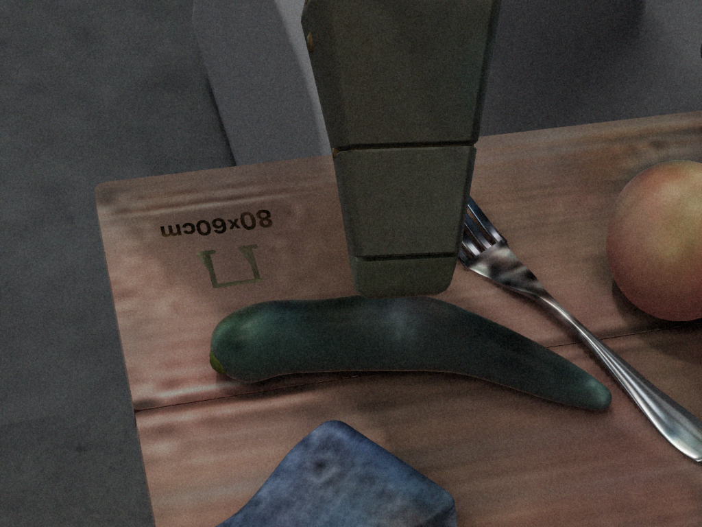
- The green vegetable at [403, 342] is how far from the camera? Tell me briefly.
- 25.7 inches, roughly.
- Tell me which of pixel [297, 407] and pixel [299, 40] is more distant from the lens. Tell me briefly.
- It would be pixel [299, 40].
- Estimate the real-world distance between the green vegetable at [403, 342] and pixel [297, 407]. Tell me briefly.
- Estimated: 2.2 inches.
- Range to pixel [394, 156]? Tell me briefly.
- 15.3 inches from the camera.
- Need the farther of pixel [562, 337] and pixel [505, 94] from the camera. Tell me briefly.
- Pixel [505, 94].
